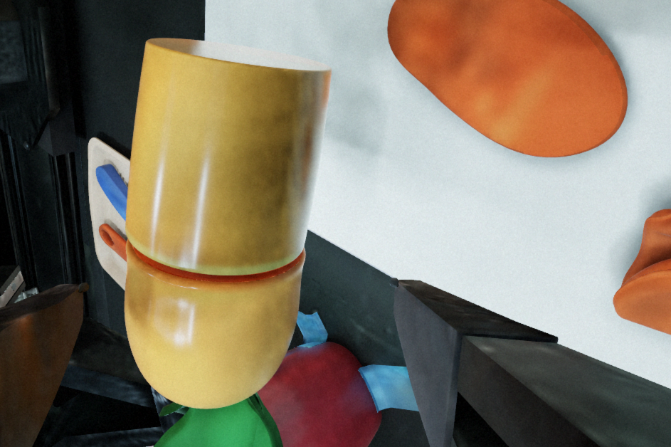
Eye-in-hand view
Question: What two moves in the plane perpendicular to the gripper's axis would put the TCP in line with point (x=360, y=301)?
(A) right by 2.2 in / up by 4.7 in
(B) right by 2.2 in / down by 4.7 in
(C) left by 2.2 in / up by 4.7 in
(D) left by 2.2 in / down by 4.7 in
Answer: (B) right by 2.2 in / down by 4.7 in

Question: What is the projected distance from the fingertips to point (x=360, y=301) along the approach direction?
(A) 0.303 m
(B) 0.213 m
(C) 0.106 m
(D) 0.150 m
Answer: (D) 0.150 m

